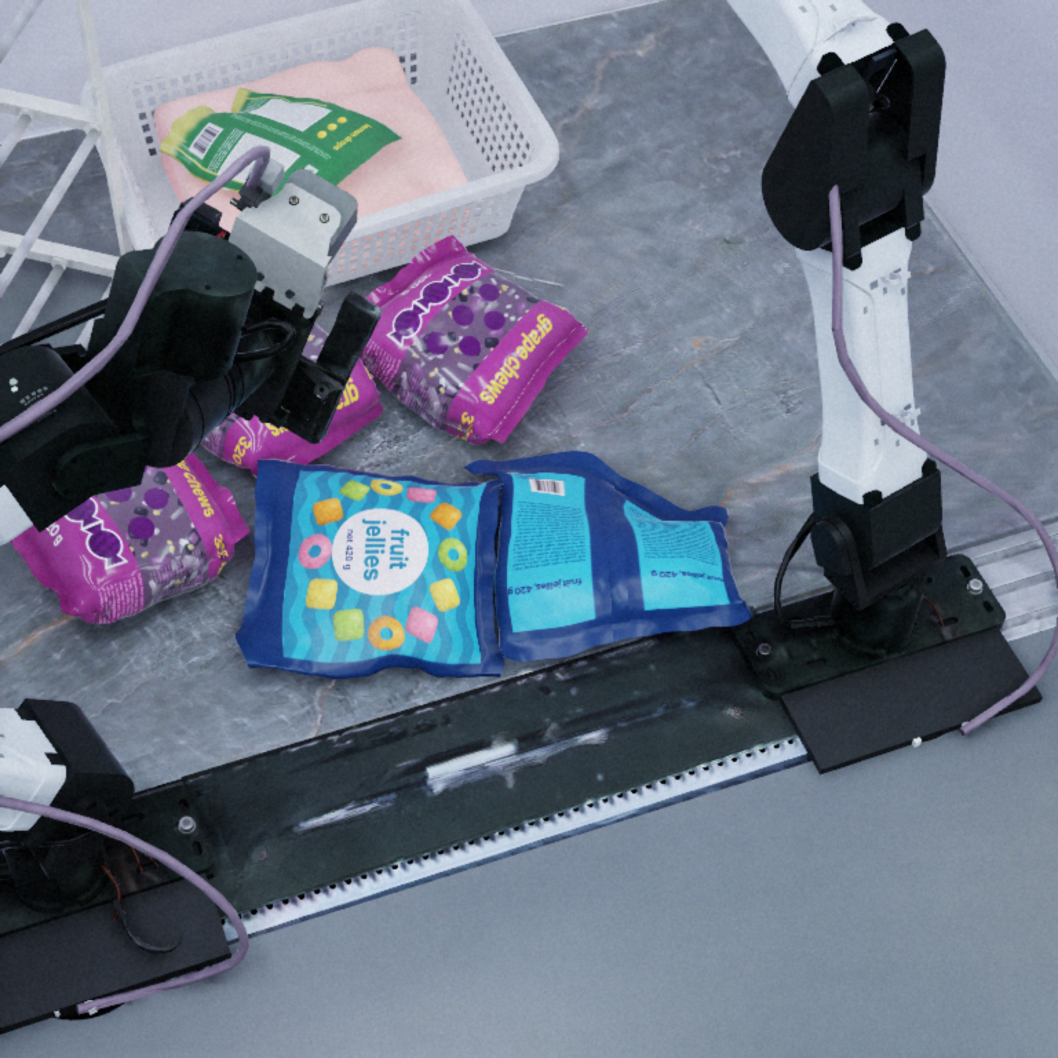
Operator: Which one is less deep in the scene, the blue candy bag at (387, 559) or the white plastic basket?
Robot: The blue candy bag.
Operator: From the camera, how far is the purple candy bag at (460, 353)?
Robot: About 5 ft.
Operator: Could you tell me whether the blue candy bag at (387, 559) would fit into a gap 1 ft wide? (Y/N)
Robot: Y.
